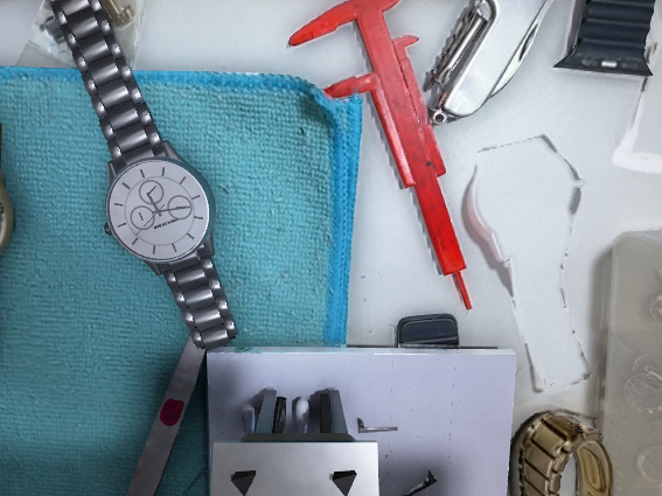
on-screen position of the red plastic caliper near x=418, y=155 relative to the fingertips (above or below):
above
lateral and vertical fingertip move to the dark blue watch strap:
right by 10.4 cm and up by 13.9 cm
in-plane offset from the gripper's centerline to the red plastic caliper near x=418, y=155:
right by 4.3 cm and up by 9.6 cm
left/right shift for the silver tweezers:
left by 4.6 cm
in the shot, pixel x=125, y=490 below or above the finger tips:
below
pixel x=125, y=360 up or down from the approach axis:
up
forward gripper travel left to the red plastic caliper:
1.4 cm
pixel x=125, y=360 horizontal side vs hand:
left
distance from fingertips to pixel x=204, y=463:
5.1 cm
